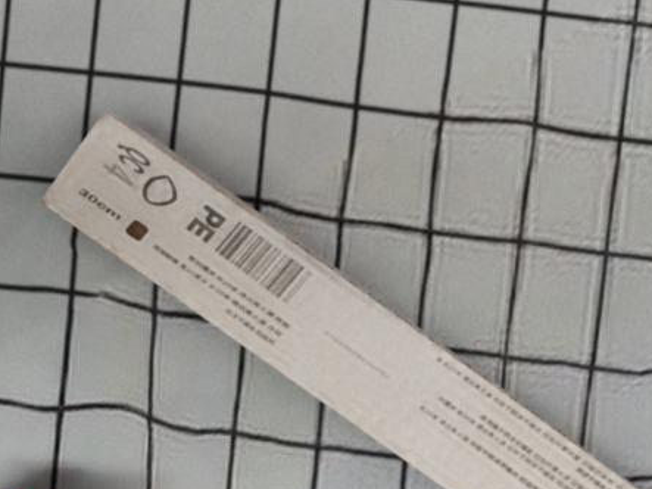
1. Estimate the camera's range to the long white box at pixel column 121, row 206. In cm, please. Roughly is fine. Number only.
25
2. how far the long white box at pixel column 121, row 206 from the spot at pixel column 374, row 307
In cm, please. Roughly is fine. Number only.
10
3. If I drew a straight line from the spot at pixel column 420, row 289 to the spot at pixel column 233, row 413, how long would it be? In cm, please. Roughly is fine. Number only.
10
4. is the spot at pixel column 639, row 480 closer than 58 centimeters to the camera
Yes
